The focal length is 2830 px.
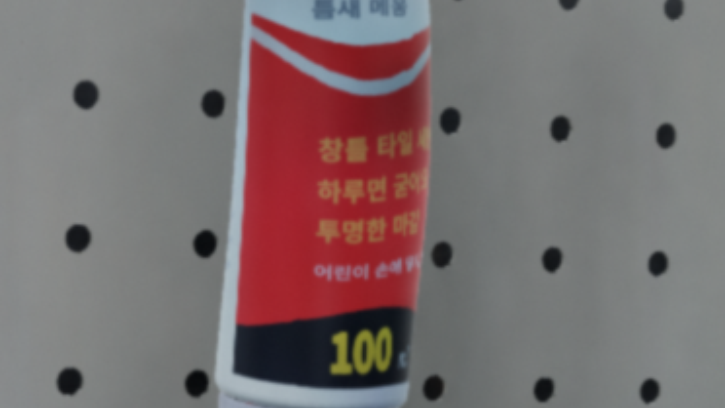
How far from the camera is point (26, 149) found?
564 millimetres

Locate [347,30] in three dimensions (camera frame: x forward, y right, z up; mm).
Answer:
(483, -2, 30)

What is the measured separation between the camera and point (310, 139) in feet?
1.58

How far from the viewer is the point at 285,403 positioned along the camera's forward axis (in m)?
0.49

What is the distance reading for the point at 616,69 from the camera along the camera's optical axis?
0.64 meters

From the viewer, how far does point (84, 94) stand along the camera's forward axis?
0.60 meters

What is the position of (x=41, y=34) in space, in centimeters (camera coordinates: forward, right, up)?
(56.4, -6.4, 3.4)

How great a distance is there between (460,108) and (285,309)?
0.14 metres

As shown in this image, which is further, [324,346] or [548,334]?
[548,334]

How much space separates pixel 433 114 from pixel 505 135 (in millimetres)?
19

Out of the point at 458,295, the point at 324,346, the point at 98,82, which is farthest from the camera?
the point at 458,295

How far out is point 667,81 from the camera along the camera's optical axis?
643 millimetres

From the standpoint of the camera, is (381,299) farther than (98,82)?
No

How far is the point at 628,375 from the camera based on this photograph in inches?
25.23

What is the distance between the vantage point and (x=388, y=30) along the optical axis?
0.49 metres

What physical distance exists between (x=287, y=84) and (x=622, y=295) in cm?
17.7

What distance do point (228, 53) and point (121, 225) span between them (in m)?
0.04

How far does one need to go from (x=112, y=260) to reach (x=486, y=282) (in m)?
0.09

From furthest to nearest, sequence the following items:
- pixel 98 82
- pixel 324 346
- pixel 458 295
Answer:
pixel 458 295, pixel 98 82, pixel 324 346

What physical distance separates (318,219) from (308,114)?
0.02 metres

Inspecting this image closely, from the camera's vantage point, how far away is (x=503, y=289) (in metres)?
0.62

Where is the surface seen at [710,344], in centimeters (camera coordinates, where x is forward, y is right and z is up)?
(65.2, 8.0, -3.2)

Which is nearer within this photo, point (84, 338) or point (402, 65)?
point (402, 65)
